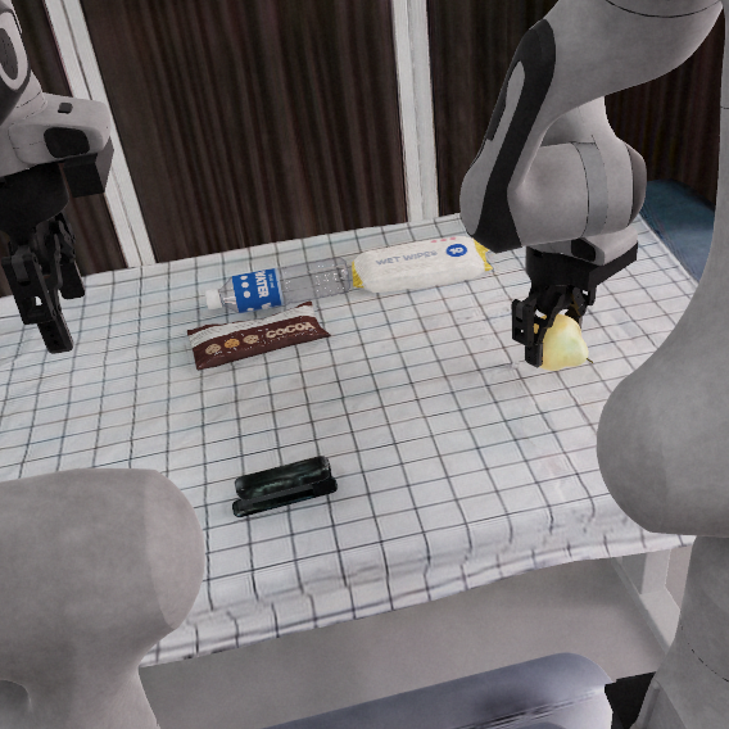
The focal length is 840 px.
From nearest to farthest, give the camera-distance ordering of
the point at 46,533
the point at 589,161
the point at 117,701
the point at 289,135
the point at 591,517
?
the point at 46,533 < the point at 117,701 < the point at 589,161 < the point at 591,517 < the point at 289,135

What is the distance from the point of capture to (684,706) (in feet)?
2.08

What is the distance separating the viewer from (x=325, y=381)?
1166mm

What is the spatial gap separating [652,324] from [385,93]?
23.36 inches

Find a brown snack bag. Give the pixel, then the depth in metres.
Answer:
[285,329], 1.251 metres

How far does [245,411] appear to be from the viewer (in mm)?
1132

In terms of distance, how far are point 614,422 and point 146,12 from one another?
106.8 centimetres

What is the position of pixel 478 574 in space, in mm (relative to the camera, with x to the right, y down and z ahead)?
(124, 229, 919)

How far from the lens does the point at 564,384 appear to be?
1.10 metres

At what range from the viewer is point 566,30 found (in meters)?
0.66

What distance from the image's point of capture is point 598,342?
3.843 feet

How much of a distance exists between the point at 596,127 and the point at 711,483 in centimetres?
48.8

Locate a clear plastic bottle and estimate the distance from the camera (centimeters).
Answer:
(336, 280), 131.3 centimeters

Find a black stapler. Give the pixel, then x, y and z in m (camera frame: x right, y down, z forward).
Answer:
[253,489], at (-0.126, 0.142, 0.953)

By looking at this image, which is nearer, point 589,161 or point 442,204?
point 589,161

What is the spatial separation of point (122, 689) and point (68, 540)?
0.13 metres

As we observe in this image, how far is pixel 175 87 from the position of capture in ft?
4.39

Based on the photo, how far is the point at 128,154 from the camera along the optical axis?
1379mm

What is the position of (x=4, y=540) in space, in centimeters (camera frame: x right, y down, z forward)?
(-18.9, 9.3, 43.8)

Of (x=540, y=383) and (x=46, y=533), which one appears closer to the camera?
(x=46, y=533)

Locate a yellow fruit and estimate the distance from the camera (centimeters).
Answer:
(564,353), 104.9 centimeters
